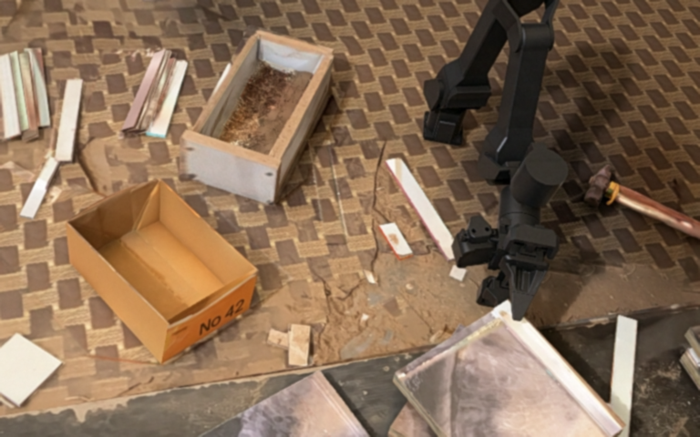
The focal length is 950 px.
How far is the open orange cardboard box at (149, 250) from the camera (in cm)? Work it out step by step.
Real size ≈ 23.3 cm
Edge pixels: (103, 198), (219, 327)
Apparent size = √((219 - 103)² + (327 - 198)²) = 173 px
Depth = focal length × real size / apparent size = 950 × 23.3 / 173 = 127.9 cm
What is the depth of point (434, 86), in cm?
146.9
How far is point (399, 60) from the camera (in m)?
1.680
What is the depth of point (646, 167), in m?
1.587
